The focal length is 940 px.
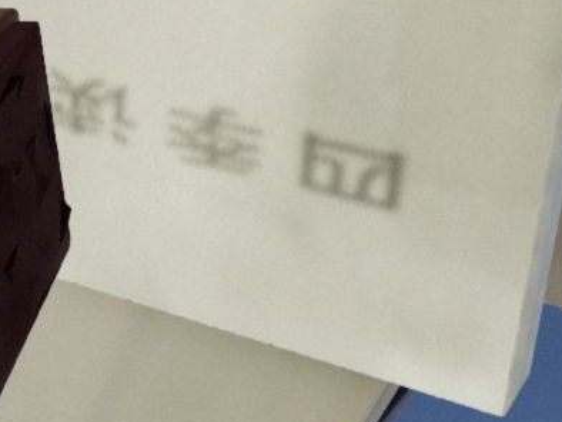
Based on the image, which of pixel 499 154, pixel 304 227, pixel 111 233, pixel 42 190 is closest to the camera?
pixel 42 190

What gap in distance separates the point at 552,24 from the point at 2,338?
95 mm

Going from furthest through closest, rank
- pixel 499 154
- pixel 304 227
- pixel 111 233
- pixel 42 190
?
pixel 111 233
pixel 304 227
pixel 499 154
pixel 42 190

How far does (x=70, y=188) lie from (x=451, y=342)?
8.1 cm

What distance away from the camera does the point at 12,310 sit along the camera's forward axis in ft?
0.227

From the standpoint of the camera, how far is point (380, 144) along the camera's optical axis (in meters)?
0.151

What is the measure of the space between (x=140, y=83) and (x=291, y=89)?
31mm

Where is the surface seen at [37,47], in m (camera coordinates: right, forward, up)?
(-0.019, 0.074, 0.013)

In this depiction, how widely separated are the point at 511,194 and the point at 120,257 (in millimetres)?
80

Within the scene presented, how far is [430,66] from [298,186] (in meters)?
0.032

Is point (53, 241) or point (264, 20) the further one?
point (264, 20)

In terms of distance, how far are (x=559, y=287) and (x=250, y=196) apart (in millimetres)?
324

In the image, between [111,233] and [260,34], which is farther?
[111,233]

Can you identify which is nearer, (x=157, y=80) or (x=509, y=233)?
(x=509, y=233)

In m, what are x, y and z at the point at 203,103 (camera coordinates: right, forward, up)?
(-0.014, 0.166, 0.019)

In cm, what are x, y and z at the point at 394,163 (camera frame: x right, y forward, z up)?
(1.8, 15.1, 0.8)

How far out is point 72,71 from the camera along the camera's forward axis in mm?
178

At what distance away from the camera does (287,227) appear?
0.165 m

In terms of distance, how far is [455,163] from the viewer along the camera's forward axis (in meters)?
0.146

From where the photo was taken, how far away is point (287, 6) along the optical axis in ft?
0.500

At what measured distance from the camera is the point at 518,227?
5.66 inches

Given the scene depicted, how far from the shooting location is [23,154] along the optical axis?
72mm

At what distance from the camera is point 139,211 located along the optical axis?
0.180m
